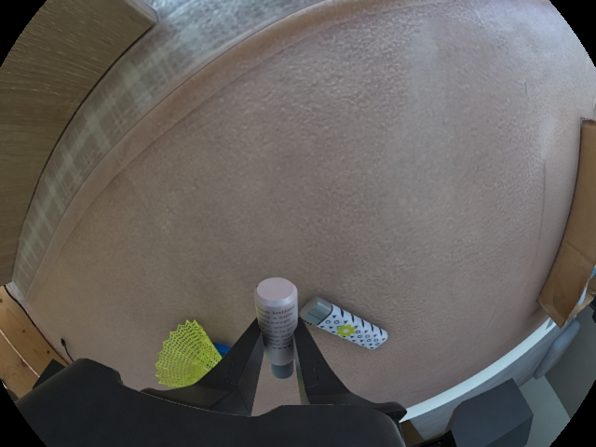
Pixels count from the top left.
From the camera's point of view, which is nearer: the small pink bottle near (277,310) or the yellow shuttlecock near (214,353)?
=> small pink bottle
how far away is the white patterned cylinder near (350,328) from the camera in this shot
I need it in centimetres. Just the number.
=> 17.2
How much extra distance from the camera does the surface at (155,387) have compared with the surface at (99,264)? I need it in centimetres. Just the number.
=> 9.8
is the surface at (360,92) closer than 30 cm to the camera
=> yes
